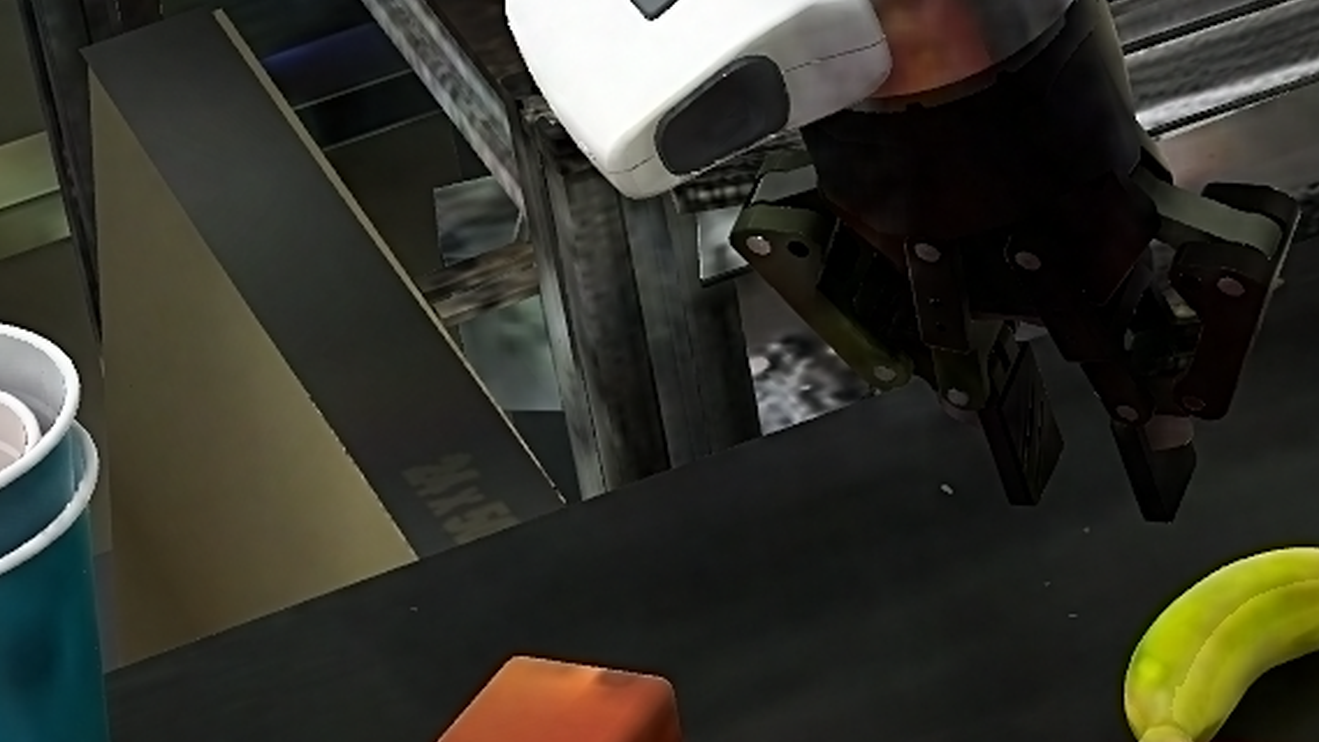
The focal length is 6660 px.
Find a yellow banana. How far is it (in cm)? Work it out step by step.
Position in the image: (1315, 601)
Endpoints: (1205, 577), (1270, 668)
Apparent size = √((1270 − 1205)² + (668 − 577)²) = 112 px
Physical size ≈ 2.8 cm
Depth = focal length × physical size / apparent size = 6660 × 2.8 / 112 = 166.5 cm
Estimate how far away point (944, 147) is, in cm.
146.4
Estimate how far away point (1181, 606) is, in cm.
165.6
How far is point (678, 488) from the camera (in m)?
1.798
